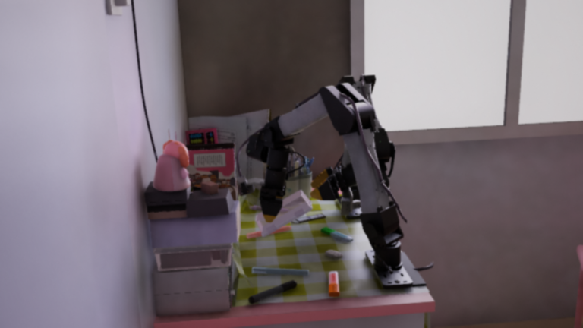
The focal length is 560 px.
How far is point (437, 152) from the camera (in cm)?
215.8
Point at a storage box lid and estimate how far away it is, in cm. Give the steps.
Position in the image: (192, 247)
Edge pixels: (153, 251), (232, 246)
Apparent span = sqrt((232 - 153)**2 + (251 - 246)**2) = 79 px
Physical span ~ 16.3 cm
Depth = focal length * physical span / apparent span = 560 * 16.3 / 79 = 115.5 cm
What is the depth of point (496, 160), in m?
2.19
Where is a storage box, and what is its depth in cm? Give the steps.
Position in the image: (215, 258)
Edge pixels: (156, 262), (231, 256)
Apparent span = sqrt((231 - 156)**2 + (262 - 256)**2) = 75 px
Physical span ~ 15.6 cm
Depth = focal length * physical span / apparent span = 560 * 15.6 / 75 = 116.5 cm
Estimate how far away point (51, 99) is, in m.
0.64
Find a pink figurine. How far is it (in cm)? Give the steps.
Position in the image: (168, 169)
Edge pixels: (172, 140), (172, 191)
Apparent span = 191 - 140 = 51 px
Physical span ~ 10.3 cm
Depth = focal length * physical span / apparent span = 560 * 10.3 / 51 = 113.1 cm
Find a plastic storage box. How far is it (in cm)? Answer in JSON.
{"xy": [303, 204], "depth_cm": 151.7}
